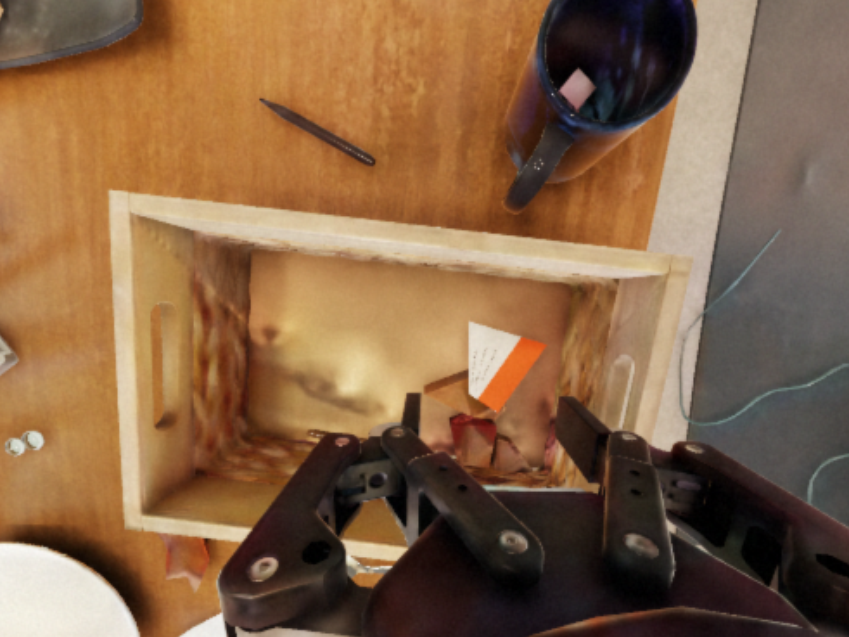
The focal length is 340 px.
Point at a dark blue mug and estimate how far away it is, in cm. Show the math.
Pixel: (606, 21)
Opposite edges: (525, 63), (656, 114)
Size in pixels = sqrt((656 - 525)^2 + (114 - 63)^2) = 141 px
True size: about 7.7 cm
Distance from the camera = focal length * true size / size in pixels = 340 * 7.7 / 141 = 18.6 cm
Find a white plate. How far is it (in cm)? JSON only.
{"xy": [9, 634], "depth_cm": 35.6}
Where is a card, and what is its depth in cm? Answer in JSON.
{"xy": [486, 355], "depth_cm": 27.5}
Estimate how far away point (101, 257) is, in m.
0.295
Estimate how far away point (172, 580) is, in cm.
34.6
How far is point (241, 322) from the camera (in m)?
0.280
